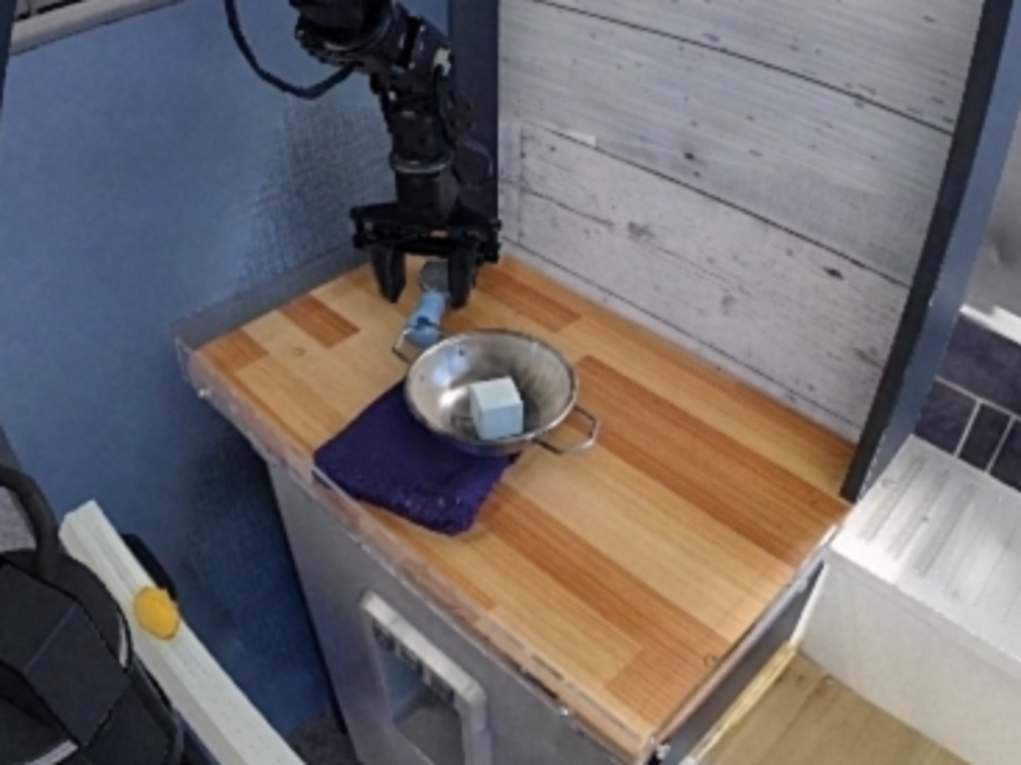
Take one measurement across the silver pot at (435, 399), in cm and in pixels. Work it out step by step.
Actual size ~ 9.6 cm
Edge pixels: (403, 385), (575, 399)
Size in pixels = sqrt((575 - 403)**2 + (399 - 385)**2) = 173 px
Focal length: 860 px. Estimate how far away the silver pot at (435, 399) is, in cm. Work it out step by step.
Distance = focal length * actual size / size in pixels = 860 * 9.6 / 173 = 47.7 cm
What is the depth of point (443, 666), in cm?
49.7
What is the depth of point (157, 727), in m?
0.290
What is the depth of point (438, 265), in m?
0.619
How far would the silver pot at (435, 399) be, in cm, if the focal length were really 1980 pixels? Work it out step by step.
Distance = focal length * actual size / size in pixels = 1980 * 9.6 / 173 = 109.9 cm
